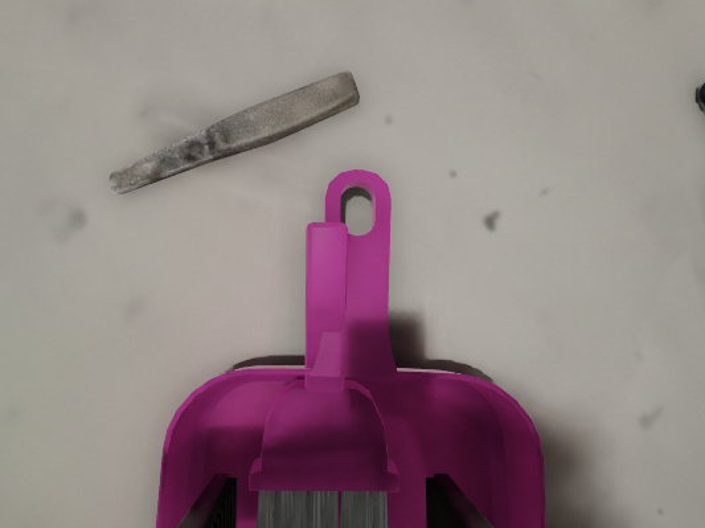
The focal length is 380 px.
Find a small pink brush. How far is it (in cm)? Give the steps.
Location: (310, 443)
Opposite edges: (261, 451), (387, 451)
Size in the image = 387 − 261 = 126 px
Actual size ≈ 4.3 cm
Depth = focal length × actual size / size in the image = 380 × 4.3 / 126 = 13.0 cm
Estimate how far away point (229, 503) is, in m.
0.11
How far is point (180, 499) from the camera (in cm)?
13.5
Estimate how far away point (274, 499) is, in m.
0.14
